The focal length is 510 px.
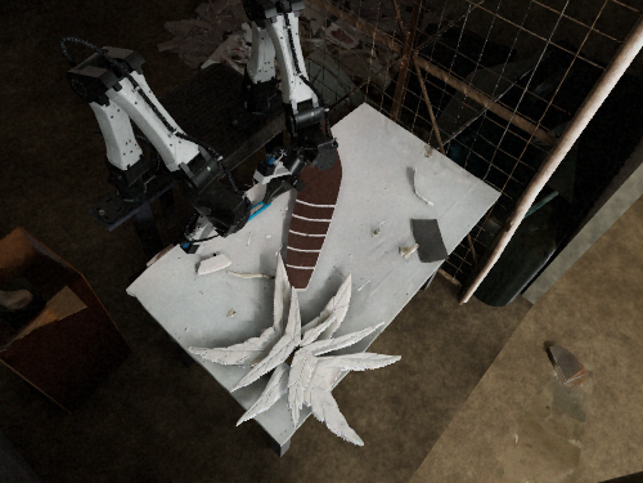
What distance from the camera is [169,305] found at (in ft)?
3.64

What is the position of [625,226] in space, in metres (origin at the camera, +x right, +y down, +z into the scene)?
(1.361, -0.068, 2.288)

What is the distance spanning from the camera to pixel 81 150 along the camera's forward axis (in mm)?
2026

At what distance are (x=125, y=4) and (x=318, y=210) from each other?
77.19 inches

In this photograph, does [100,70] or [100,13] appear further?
[100,13]

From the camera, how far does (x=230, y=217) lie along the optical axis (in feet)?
3.31

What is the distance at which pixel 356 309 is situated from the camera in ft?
3.74

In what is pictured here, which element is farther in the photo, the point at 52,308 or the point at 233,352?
the point at 52,308

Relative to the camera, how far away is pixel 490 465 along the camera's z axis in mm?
1681

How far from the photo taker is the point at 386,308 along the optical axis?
1.15 m

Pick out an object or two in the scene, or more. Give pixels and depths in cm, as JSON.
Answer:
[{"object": "white palm leaves", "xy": [292, 363], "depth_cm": 101.2}, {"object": "dark grey sheet", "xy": [422, 231], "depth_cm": 126.8}]

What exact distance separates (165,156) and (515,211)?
89.8 cm

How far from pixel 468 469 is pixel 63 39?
1645 mm

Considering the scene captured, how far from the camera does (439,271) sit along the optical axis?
5.889ft

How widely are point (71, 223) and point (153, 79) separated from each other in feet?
2.66

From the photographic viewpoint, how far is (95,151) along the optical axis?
79.83 inches

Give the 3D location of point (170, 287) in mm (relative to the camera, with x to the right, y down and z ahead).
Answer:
(-339, 104, 1133)
